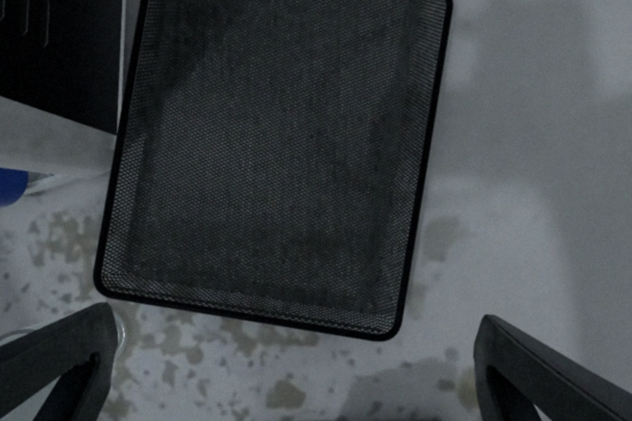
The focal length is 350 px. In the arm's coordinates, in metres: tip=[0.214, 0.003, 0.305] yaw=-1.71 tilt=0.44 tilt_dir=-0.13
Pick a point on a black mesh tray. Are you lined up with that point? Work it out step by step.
Black mesh tray: at (410, 17)
Where the gripper would land: (306, 238)
Gap right in the image ≈ 0.094 m
Gap up in the image ≈ 0.216 m
Image right, in the arm's axes = (cos(yaw), sin(yaw)) = (cos(-1.71), sin(-1.71)) = (-0.139, -0.990)
Image up, in the arm's axes = (-sin(yaw), cos(yaw)) = (0.990, -0.139)
Move = gap right × image right + gap up × image up = 0.094 × (-0.139, -0.990) + 0.216 × (0.990, -0.139) = (0.201, -0.123) m
New position = tip + move = (0.214, 0.003) + (0.201, -0.123) = (0.415, -0.120) m
Distance to move = √(0.201² + (-0.123)²) = 0.236 m
Lined up (within 0.02 m)? 0.236 ≥ 0.02, so no
